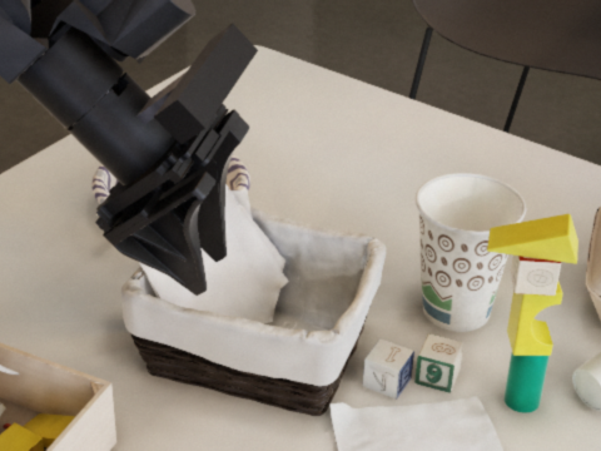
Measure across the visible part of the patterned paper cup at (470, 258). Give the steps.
True size: about 13.4 cm
Edges: (470, 172), (470, 330)
Size in the image = 330 - 172 = 158 px
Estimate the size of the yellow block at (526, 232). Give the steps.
True size: about 6.1 cm
Edges: (493, 228), (578, 240)
Size in the image = sqrt((578 - 493)^2 + (240 - 228)^2) = 86 px
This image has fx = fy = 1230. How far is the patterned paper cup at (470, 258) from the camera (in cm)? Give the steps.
Distance = focal length * true size / size in the image = 1230 * 13.4 / 158 = 104.3 cm
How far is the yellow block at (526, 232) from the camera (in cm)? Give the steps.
Distance = focal length * true size / size in the image = 1230 * 6.1 / 86 = 87.2 cm
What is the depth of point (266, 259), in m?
1.037
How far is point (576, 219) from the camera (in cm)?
119.3
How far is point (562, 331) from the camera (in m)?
1.055
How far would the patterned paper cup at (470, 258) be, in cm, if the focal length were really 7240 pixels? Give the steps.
Distance = focal length * true size / size in the image = 7240 * 13.4 / 158 = 614.0 cm
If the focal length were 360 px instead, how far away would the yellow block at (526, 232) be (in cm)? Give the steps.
Distance = focal length * true size / size in the image = 360 * 6.1 / 86 = 25.5 cm
